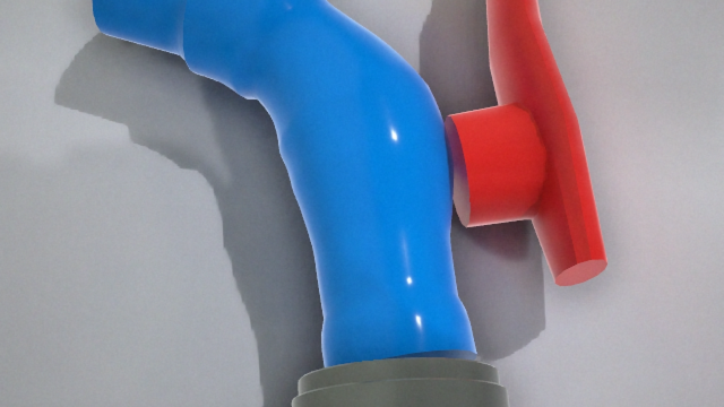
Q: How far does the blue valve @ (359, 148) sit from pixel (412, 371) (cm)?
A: 3.5 cm
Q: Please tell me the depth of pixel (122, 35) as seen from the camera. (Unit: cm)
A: 14.8 cm
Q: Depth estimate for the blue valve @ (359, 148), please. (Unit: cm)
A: 12.3 cm
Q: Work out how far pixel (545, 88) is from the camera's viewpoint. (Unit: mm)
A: 127 mm
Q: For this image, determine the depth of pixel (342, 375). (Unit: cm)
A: 11.0 cm
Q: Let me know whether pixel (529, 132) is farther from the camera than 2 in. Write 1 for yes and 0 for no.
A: 1
